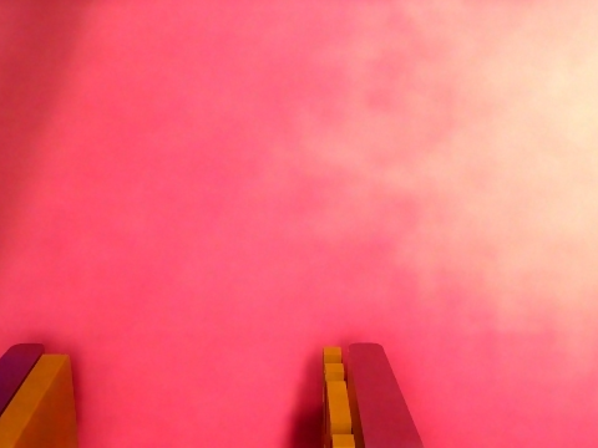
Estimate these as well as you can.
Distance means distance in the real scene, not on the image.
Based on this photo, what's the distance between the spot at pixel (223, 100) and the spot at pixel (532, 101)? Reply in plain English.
Close to 1.6in.
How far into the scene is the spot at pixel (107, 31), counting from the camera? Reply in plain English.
About 4.0in.
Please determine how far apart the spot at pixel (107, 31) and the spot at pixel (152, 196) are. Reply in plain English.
Straight line: 0.9in.
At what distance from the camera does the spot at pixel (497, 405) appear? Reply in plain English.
Around 3.8in.
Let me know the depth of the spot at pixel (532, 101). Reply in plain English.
Approximately 4.0in.
